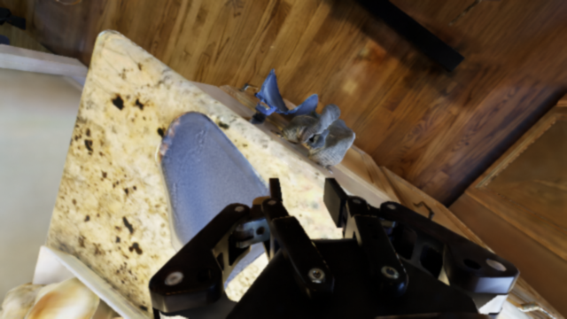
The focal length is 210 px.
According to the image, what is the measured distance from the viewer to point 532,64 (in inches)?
33.49

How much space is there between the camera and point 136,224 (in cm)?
33.2

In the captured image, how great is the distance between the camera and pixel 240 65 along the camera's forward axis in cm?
116.5

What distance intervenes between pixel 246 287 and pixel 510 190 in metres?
0.93

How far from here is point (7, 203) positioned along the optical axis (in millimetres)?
634

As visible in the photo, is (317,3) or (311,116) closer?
(311,116)

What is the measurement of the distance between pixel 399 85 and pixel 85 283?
3.931 feet

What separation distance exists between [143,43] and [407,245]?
5.486ft

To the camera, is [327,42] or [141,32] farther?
[141,32]

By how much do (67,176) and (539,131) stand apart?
1341mm

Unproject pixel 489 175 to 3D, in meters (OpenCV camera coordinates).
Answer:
(0.806, 0.064, 0.836)

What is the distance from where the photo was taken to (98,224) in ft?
1.17

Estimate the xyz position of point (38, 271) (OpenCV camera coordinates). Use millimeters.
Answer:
(-433, 198, 378)

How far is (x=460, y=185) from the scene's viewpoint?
3.305ft

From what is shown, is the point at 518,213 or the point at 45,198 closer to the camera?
the point at 518,213

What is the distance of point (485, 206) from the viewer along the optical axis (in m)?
0.77

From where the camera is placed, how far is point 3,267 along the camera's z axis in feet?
1.71
